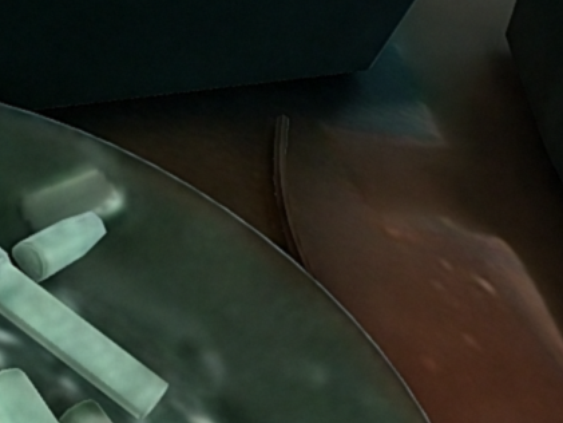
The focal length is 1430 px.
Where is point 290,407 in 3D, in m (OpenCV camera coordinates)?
(0.001, 0.029, 0.215)

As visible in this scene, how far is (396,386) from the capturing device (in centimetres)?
21.9

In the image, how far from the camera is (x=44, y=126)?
22.4cm

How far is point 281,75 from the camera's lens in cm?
31.5

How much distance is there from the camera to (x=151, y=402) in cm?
19.8

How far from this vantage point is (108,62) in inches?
10.21

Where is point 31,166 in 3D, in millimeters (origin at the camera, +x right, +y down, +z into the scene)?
(-39, -7, 220)

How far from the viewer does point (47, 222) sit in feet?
0.71

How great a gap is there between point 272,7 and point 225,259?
0.08 meters

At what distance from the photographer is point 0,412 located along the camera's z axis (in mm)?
180

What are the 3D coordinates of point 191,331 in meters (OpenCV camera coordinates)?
(-0.014, 0.018, 0.219)

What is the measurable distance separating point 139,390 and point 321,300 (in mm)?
41

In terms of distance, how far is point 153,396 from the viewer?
7.78 inches

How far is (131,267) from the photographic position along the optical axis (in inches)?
8.72
